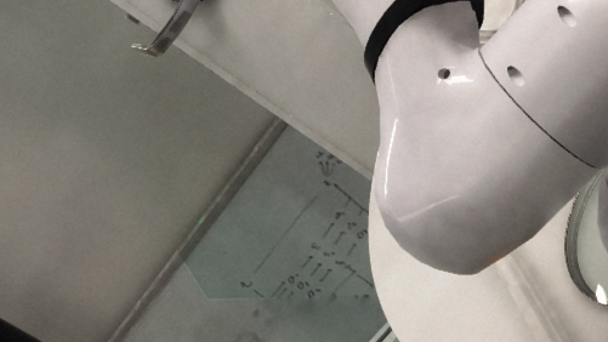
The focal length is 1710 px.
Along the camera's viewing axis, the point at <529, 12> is 104 centimeters out.
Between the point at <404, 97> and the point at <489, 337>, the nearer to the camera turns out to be the point at <404, 97>.
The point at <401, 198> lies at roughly 107 centimeters from the camera.
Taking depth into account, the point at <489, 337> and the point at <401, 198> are 85 centimeters apart.
